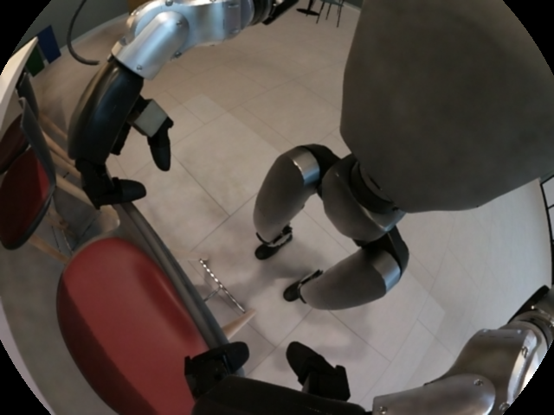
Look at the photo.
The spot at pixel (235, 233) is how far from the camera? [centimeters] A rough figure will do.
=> About 100 centimeters.
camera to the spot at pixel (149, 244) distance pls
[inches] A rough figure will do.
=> About 7 inches.
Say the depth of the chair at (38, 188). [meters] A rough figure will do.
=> About 0.34 meters.
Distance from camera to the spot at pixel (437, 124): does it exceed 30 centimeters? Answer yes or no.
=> No.
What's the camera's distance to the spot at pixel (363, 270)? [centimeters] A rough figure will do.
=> About 31 centimeters.
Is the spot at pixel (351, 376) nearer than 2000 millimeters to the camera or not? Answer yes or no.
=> Yes.
